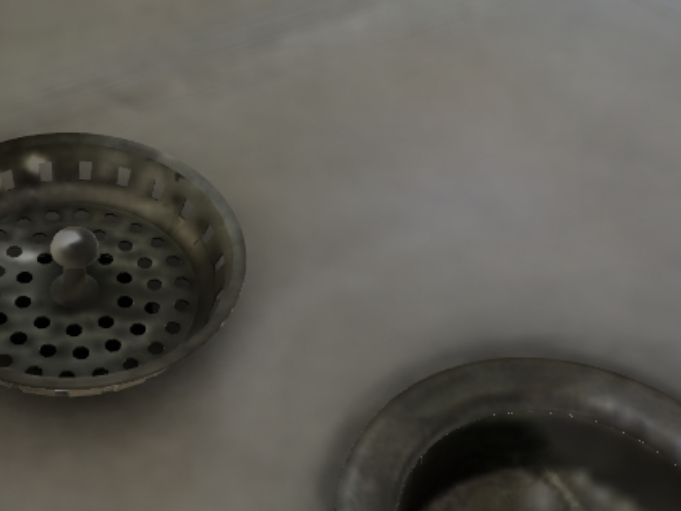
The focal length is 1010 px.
Prompt: From the camera, how far is the steel sink strainer seen at (67, 288)?
Response: 25.0 centimetres

Prompt: Does the point at (552, 401) or the point at (511, 220) sit farther from the camera?
Response: the point at (511, 220)

Prompt: I want to know how far the point at (499, 34) is from the camera.
Response: 40.8 centimetres

Prompt: which is deeper the point at (642, 244) or the point at (180, 233)
Response: the point at (642, 244)

Prompt: How far from the point at (552, 401) is the steel sink strainer seen at (67, 288)?
Response: 13.1 centimetres

Prompt: What's the camera's distance to the point at (338, 49)?
Response: 38.3 centimetres

Prompt: the depth at the point at (536, 469)?
Response: 28.8 centimetres

